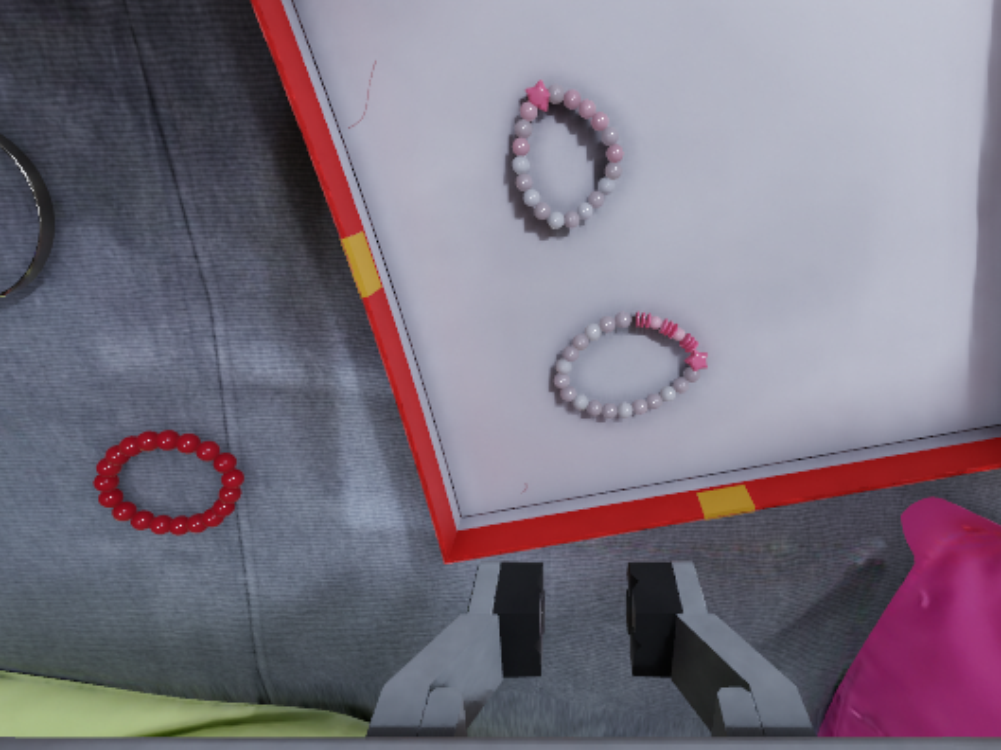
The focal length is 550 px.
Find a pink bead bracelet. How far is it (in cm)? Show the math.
Pixel: (568, 97)
Endpoints: (513, 145), (622, 173)
Apparent size = √((622 - 513)² + (173 - 145)²) = 113 px
Physical size ≈ 4.2 cm
Distance = focal length · physical size / apparent size = 550 · 4.2 / 113 = 20.4 cm
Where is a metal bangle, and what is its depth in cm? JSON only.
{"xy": [36, 182], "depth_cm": 21.7}
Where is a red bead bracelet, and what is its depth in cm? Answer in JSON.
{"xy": [161, 521], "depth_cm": 27.2}
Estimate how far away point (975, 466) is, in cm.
23.4
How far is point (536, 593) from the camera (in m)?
0.115
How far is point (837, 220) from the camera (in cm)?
22.4
